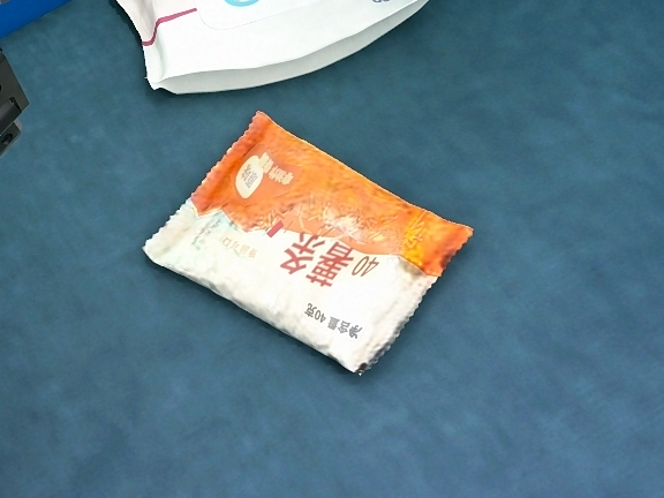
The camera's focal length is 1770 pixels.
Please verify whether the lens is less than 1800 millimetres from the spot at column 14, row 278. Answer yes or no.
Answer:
yes
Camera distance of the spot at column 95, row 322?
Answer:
866 millimetres
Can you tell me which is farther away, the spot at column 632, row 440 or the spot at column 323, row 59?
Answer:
the spot at column 323, row 59
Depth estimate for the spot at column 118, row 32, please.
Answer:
975 millimetres
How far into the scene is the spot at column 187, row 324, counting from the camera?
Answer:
864 millimetres
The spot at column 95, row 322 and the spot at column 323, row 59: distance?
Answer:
196 millimetres
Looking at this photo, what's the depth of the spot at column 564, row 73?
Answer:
951 millimetres
